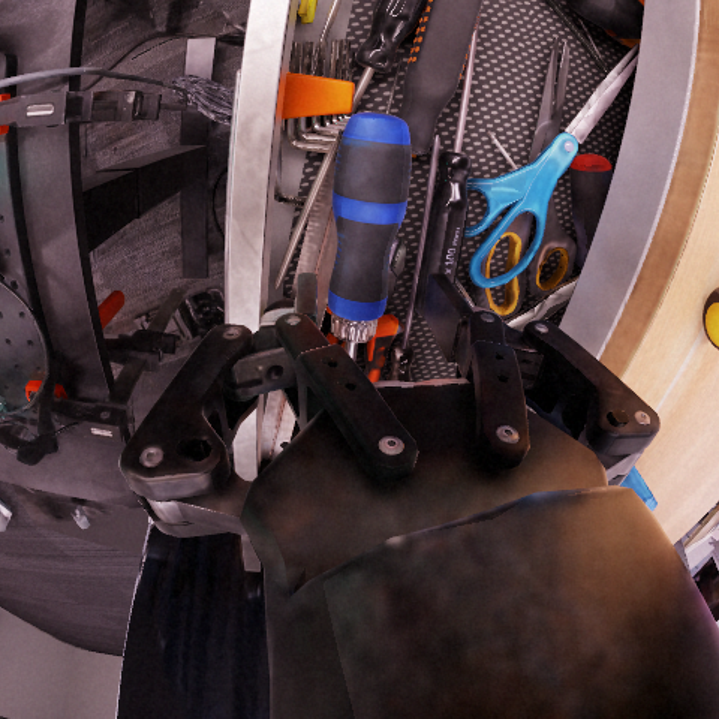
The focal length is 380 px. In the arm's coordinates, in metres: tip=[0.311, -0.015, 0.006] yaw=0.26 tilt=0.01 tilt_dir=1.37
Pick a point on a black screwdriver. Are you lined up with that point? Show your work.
Black screwdriver: at (405, 18)
Going straight down, the gripper lands at: (358, 258)
Offset right in the image ~ 0.023 m
Offset up in the image ~ 0.132 m
Image right, in the arm's axes = (cos(yaw), sin(yaw)) = (cos(0.26), sin(0.26)) = (0.966, 0.257)
Image up, in the arm's axes = (-sin(yaw), cos(yaw)) = (-0.257, 0.966)
Move = offset right * image right + offset up * image up = 0.023 * (0.966, 0.257) + 0.132 * (-0.257, 0.966) = (-0.012, 0.133) m
Target = tip + move = (0.311, -0.015) + (-0.012, 0.133) = (0.299, 0.118) m
Distance to move = sqrt((-0.012)**2 + 0.133**2) = 0.134 m
Lined up (within 0.02 m)? 0.134 >= 0.02, so no
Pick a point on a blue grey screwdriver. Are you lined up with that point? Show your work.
Blue grey screwdriver: at (387, 176)
Going straight down, the gripper lands at: (358, 258)
Offset right in the image ~ 0.011 m
Offset up in the image ~ 0.045 m
Image right, in the arm's axes = (cos(yaw), sin(yaw)) = (cos(0.26), sin(0.26)) = (0.966, 0.257)
Image up, in the arm's axes = (-sin(yaw), cos(yaw)) = (-0.257, 0.966)
Move = offset right * image right + offset up * image up = 0.011 * (0.966, 0.257) + 0.045 * (-0.257, 0.966) = (-0.001, 0.046) m
Target = tip + move = (0.311, -0.015) + (-0.001, 0.046) = (0.310, 0.031) m
Distance to move = sqrt((-0.001)**2 + 0.046**2) = 0.046 m
Lined up (within 0.02 m)? 0.046 >= 0.02, so no
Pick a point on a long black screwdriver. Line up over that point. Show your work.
Long black screwdriver: at (450, 208)
Going straight down, the gripper lands at: (358, 258)
Offset right in the image ~ 0.052 m
Offset up in the image ~ 0.027 m
Image right, in the arm's axes = (cos(yaw), sin(yaw)) = (cos(0.26), sin(0.26)) = (0.966, 0.257)
Image up, in the arm's axes = (-sin(yaw), cos(yaw)) = (-0.257, 0.966)
Move = offset right * image right + offset up * image up = 0.052 * (0.966, 0.257) + 0.027 * (-0.257, 0.966) = (0.043, 0.039) m
Target = tip + move = (0.311, -0.015) + (0.043, 0.039) = (0.354, 0.024) m
Distance to move = sqrt(0.043**2 + 0.039**2) = 0.058 m
Lined up already (within 0.02 m)? 0.058 >= 0.02, so no
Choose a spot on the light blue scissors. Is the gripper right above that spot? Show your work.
Light blue scissors: at (523, 187)
Going straight down, the gripper lands at: (358, 258)
Offset right in the image ~ 0.101 m
Offset up in the image ~ 0.042 m
Image right, in the arm's axes = (cos(yaw), sin(yaw)) = (cos(0.26), sin(0.26)) = (0.966, 0.257)
Image up, in the arm's axes = (-sin(yaw), cos(yaw)) = (-0.257, 0.966)
Move = offset right * image right + offset up * image up = 0.101 * (0.966, 0.257) + 0.042 * (-0.257, 0.966) = (0.087, 0.067) m
Target = tip + move = (0.311, -0.015) + (0.087, 0.067) = (0.398, 0.052) m
Distance to move = sqrt(0.087**2 + 0.067**2) = 0.110 m
Lined up (within 0.02 m)? 0.110 >= 0.02, so no
